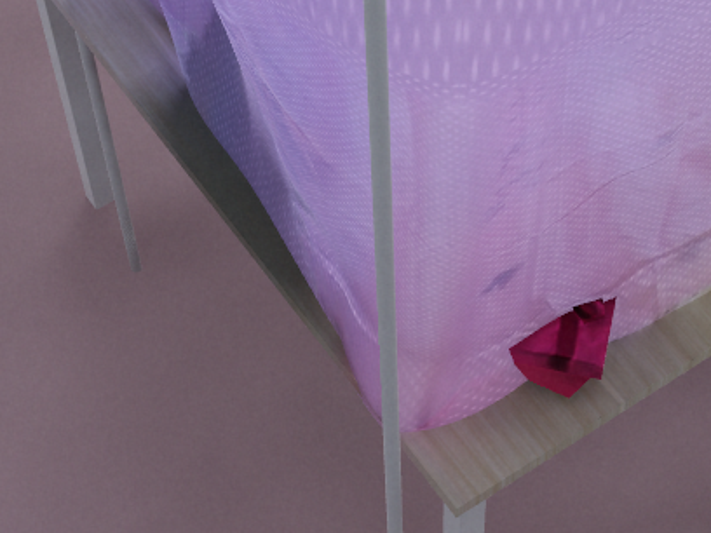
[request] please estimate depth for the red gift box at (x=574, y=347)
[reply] 246cm
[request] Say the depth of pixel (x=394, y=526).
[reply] 258cm
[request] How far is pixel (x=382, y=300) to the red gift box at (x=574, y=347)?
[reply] 42cm
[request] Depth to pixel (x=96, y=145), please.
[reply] 347cm
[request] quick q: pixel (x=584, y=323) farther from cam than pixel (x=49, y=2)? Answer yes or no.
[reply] no
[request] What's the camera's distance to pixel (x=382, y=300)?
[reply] 212cm
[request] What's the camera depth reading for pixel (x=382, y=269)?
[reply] 207cm
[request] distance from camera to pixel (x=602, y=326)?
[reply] 247cm
